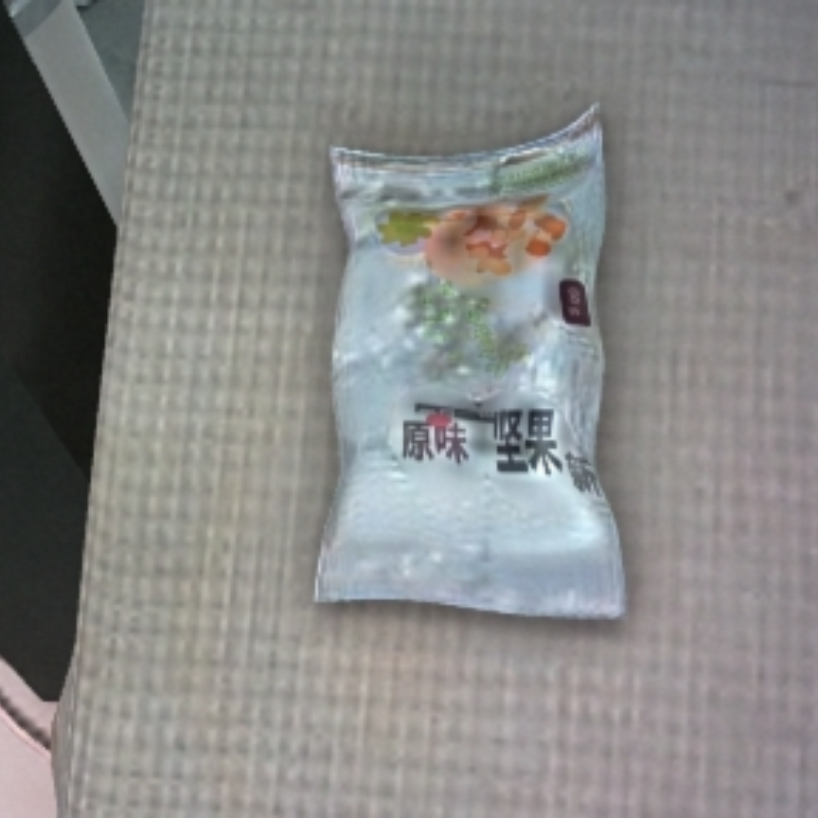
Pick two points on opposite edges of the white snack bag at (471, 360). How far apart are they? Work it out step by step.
True size ≈ 10.7 cm
Opposite edges: (333, 360), (604, 360)
Apparent size = 604 - 333 = 271 px
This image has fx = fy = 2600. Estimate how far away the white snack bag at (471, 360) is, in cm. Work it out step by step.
Depth = focal length × true size / apparent size = 2600 × 10.7 / 271 = 102.7 cm
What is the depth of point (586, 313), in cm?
102.5
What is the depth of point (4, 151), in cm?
116.8
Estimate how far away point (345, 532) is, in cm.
101.9
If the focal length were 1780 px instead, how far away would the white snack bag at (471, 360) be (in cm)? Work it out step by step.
Depth = focal length × true size / apparent size = 1780 × 10.7 / 271 = 70.3 cm
